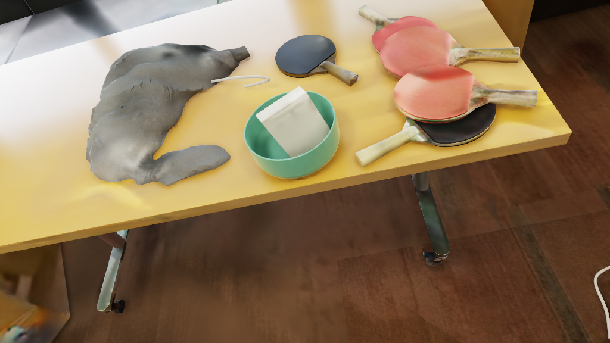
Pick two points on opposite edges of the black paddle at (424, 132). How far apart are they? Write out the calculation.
Physical size ≈ 21.7 cm
Opposite edges: (372, 144), (494, 116)
Apparent size = √((494 - 372)² + (144 - 116)²) = 125 px
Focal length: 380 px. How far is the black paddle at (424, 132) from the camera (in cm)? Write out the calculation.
Distance = focal length × physical size / apparent size = 380 × 21.7 / 125 = 66.0 cm
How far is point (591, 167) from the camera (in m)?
1.40
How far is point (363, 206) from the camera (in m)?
1.53
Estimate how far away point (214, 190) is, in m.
0.74
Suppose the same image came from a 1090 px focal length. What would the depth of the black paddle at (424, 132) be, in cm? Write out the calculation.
Distance = focal length × physical size / apparent size = 1090 × 21.7 / 125 = 189.2 cm
